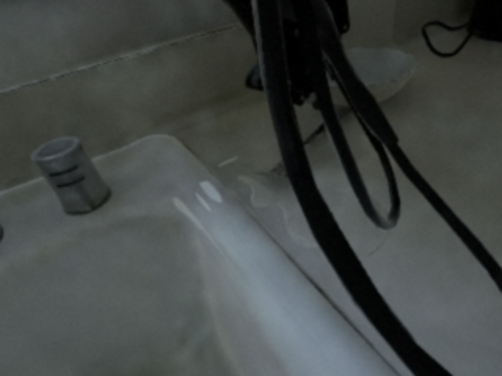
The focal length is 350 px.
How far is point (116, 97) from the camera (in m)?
0.398
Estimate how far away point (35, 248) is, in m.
0.287
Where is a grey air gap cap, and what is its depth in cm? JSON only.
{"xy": [72, 160], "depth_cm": 28.4}
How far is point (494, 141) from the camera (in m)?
0.327
